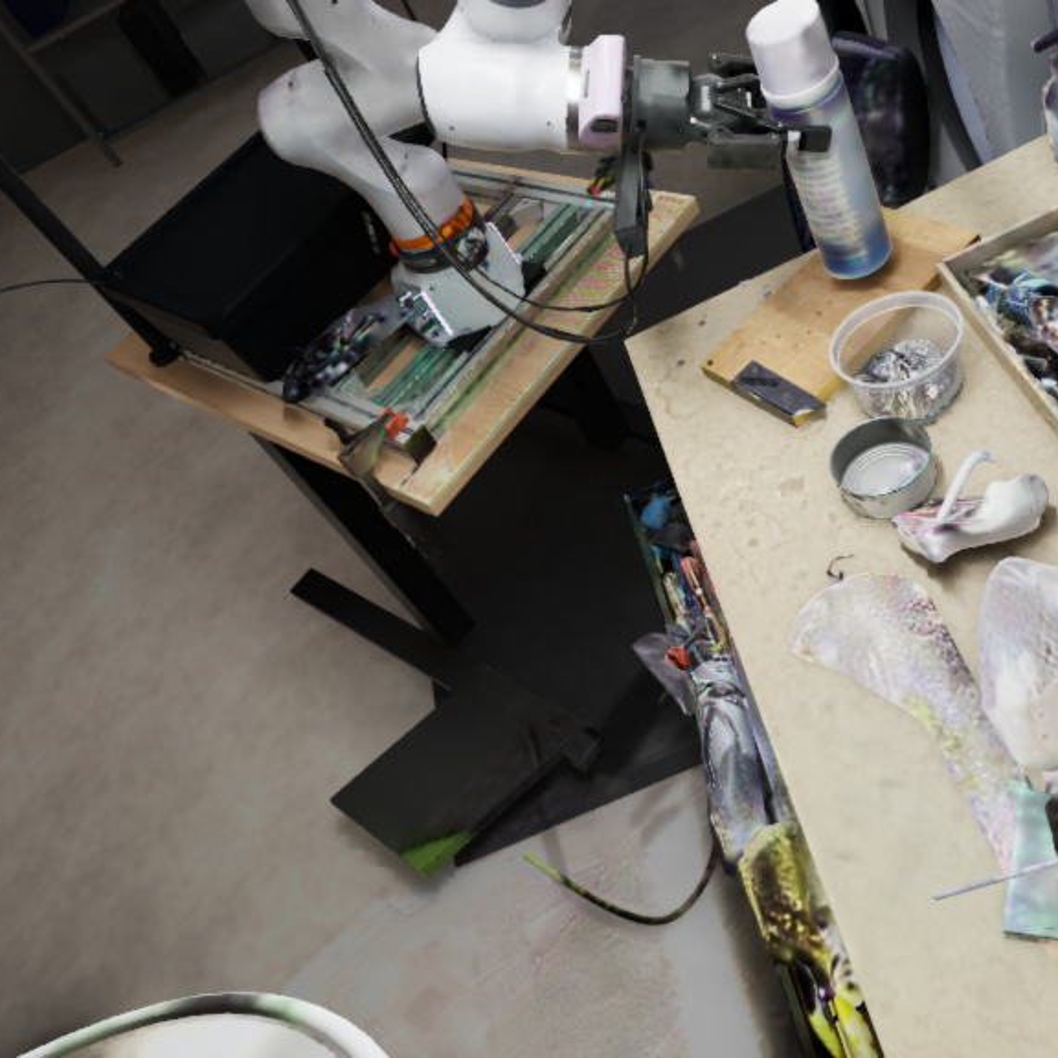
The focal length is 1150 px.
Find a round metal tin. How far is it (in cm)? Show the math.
Position in the image: (904, 476)
Edges: (839, 489), (931, 443)
Size in pixels = √((931 - 839)² + (489 - 443)²) = 103 px
Actual size ≈ 8.9 cm
Distance from the camera = focal length × actual size / size in pixels = 1150 × 8.9 / 103 = 99.4 cm
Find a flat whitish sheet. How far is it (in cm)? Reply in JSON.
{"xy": [897, 640], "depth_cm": 88.2}
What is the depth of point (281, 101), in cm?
135.8
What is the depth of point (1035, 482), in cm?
87.9
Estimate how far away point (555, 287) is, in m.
1.62
